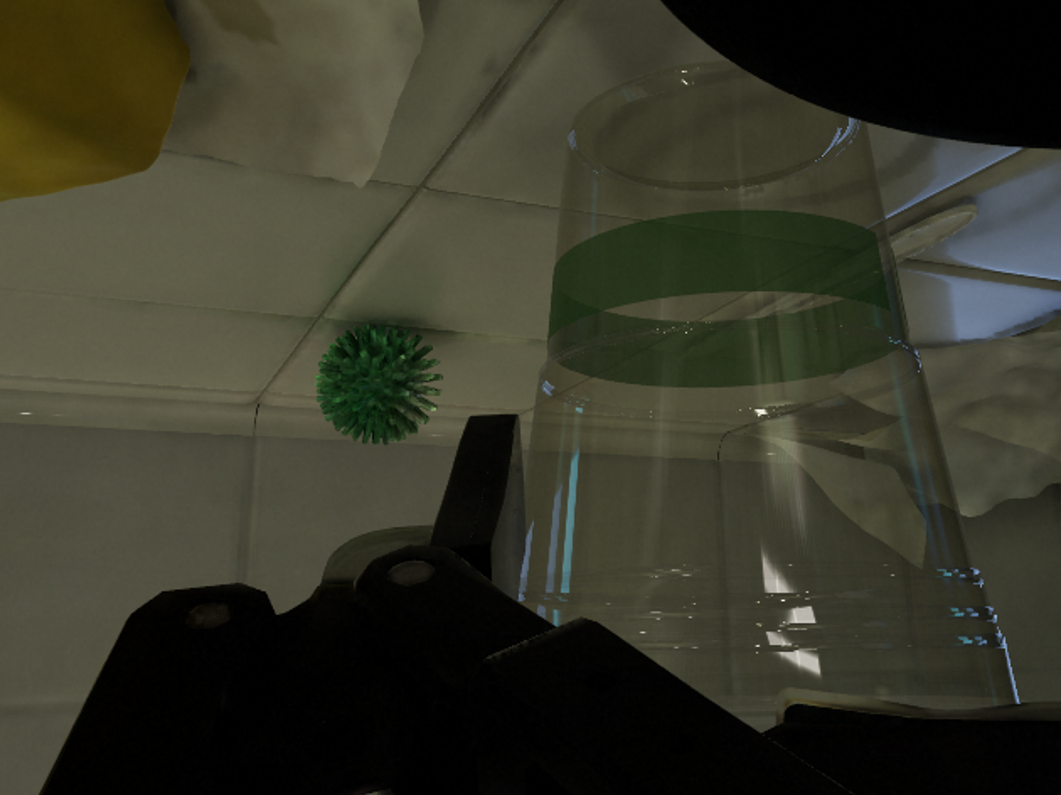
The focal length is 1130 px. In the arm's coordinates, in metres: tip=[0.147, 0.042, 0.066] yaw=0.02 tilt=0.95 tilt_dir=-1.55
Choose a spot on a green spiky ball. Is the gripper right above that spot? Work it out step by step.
Green spiky ball: at (389, 383)
Where the gripper would land: (800, 330)
Gap right in the image ≈ -0.097 m
Gap up in the image ≈ -0.162 m
Image right, in the arm's axes = (cos(yaw), sin(yaw)) = (cos(0.02), sin(0.02)) = (1.000, 0.020)
Image up, in the arm's axes = (-sin(yaw), cos(yaw)) = (-0.020, 1.000)
Move = gap right * image right + gap up * image up = -0.097 * (1.000, 0.020) + (-0.162) * (-0.020, 1.000) = (-0.094, -0.164) m
Goal = tip + move = (0.147, 0.042) + (-0.094, -0.164) = (0.053, -0.122) m
Length of the move = sqrt((-0.094)^2 + (-0.164)^2) = 0.189 m
Lined up (within 0.02 m)? 0.189 >= 0.02, so no
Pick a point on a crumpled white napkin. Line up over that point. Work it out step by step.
Crumpled white napkin: at (1058, 408)
Where the gripper would land: (800, 330)
Gap right in the image ≈ 0.135 m
Gap up in the image ≈ -0.248 m
Image right, in the arm's axes = (cos(yaw), sin(yaw)) = (cos(0.02), sin(0.02)) = (1.000, 0.020)
Image up, in the arm's axes = (-sin(yaw), cos(yaw)) = (-0.020, 1.000)
Move = gap right * image right + gap up * image up = 0.135 * (1.000, 0.020) + (-0.248) * (-0.020, 1.000) = (0.140, -0.245) m
Goal = tip + move = (0.147, 0.042) + (0.140, -0.245) = (0.287, -0.203) m
Length of the move = sqrt(0.140^2 + (-0.245)^2) = 0.282 m
Lined up before the move (within 0.02 m)? 0.282 >= 0.02, so no
